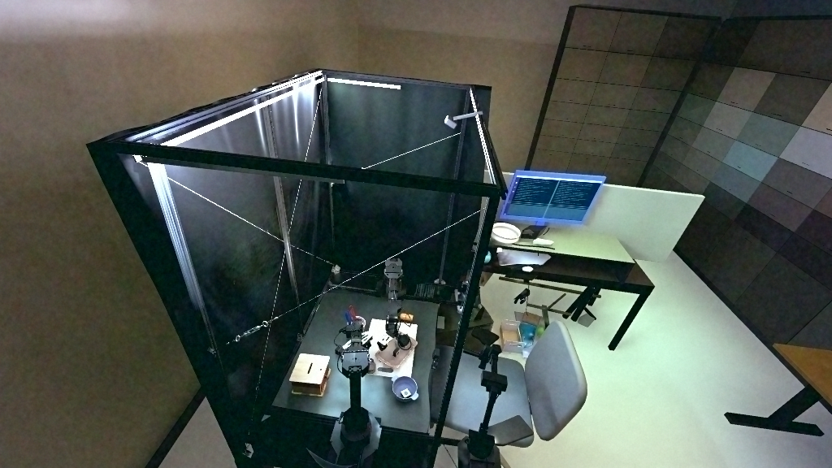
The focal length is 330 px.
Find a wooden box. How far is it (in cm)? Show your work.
Location: (305, 370)
Opposite edges: (291, 373), (328, 377)
Span in the image = sqrt((328 - 291)**2 + (377 - 373)**2) = 37 px
Physical span ~ 17.2 cm
Depth = focal length * physical span / span in the image = 330 * 17.2 / 37 = 153.4 cm
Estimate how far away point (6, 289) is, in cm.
112.0
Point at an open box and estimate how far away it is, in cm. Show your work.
Location: (506, 335)
Opposite edges: (509, 320), (514, 352)
Span in the image = sqrt((514 - 509)**2 + (352 - 320)**2) = 32 px
Physical span ~ 27.7 cm
Depth = focal length * physical span / span in the image = 330 * 27.7 / 32 = 285.7 cm
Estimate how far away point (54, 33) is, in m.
1.166
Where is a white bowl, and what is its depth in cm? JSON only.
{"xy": [509, 232], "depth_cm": 255.9}
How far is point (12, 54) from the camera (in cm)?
106.0
